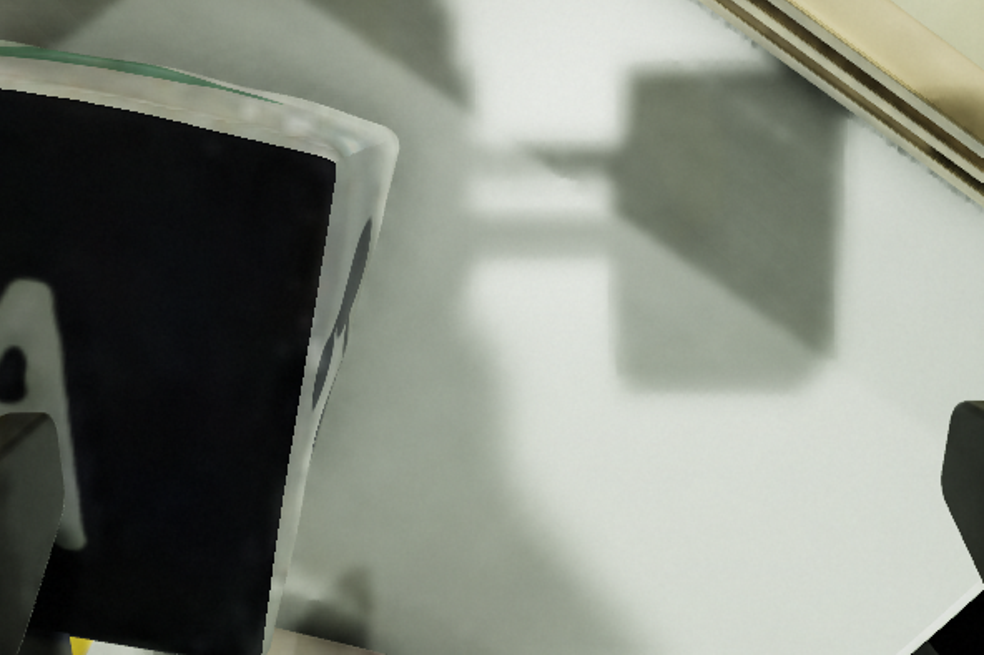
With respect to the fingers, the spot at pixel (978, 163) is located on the right.
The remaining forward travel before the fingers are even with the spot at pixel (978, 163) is 9 cm.
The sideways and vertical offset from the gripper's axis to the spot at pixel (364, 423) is 2 cm left and 6 cm down.
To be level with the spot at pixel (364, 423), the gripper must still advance 12 cm.
